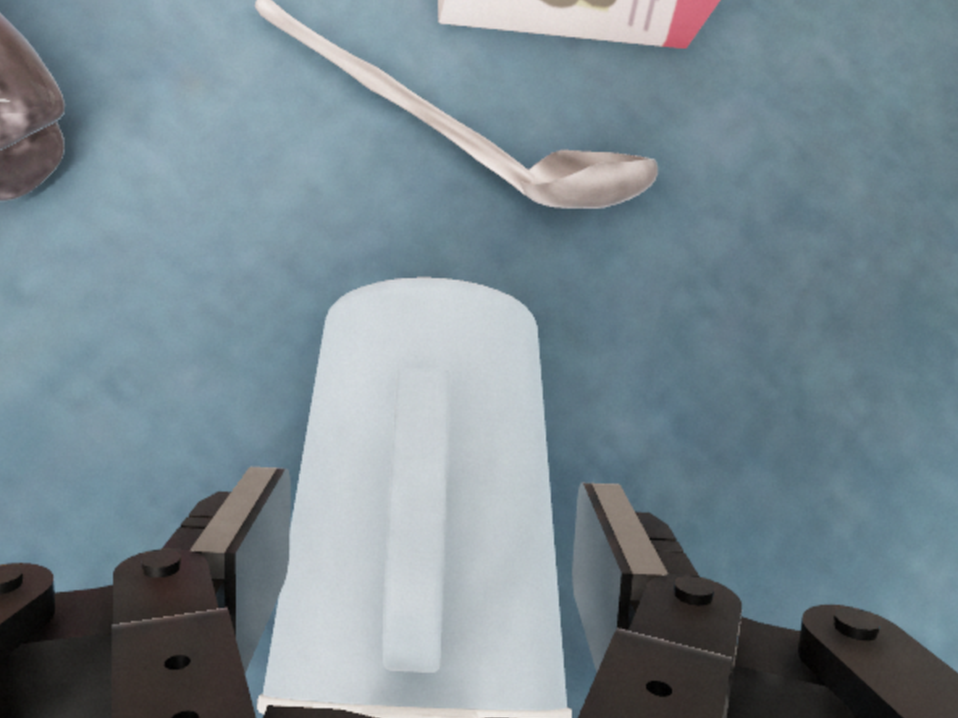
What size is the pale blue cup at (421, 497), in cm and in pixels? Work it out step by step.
True span ≈ 10.6 cm
Endpoints: (414, 706), (430, 278)
Apparent span = √((430 − 414)² + (706 − 278)²) = 428 px
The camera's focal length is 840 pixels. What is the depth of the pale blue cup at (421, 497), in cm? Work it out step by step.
Distance = focal length × true span / apparent span = 840 × 10.6 / 428 = 20.8 cm
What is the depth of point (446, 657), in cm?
18.7
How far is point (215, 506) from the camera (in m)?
0.14
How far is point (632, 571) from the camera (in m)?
0.12
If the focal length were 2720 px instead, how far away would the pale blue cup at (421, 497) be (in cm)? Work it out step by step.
Distance = focal length × true span / apparent span = 2720 × 10.6 / 428 = 67.4 cm
